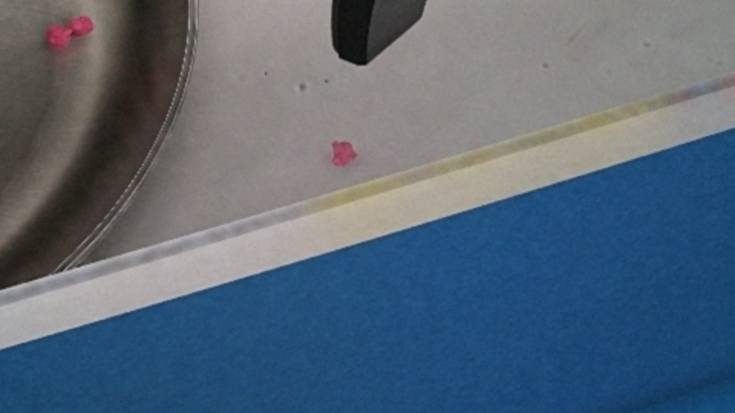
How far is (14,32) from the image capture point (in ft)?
1.893

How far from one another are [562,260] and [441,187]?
42mm

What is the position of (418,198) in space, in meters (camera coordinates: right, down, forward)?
(0.009, -0.002, 0.417)

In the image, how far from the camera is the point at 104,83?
22.13 inches

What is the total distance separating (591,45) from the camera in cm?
57.4

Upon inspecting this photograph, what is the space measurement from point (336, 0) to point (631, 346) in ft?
0.423

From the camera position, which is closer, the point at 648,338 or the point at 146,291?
the point at 146,291

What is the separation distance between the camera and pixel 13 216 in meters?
0.533

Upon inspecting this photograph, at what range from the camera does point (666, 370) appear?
1.597ft

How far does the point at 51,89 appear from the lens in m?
0.563

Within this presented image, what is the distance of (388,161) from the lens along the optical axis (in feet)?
1.797

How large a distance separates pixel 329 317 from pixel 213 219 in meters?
0.109

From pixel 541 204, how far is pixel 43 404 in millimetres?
102

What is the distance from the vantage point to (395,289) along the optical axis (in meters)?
0.434

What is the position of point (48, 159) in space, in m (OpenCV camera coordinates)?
(-0.077, -0.011, 0.546)

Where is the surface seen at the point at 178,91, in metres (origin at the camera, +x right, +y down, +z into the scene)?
(-0.045, -0.028, 0.540)

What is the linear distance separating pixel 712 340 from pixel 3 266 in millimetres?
162

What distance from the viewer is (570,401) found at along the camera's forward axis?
1.577 feet

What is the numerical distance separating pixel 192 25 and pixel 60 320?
16.6 centimetres
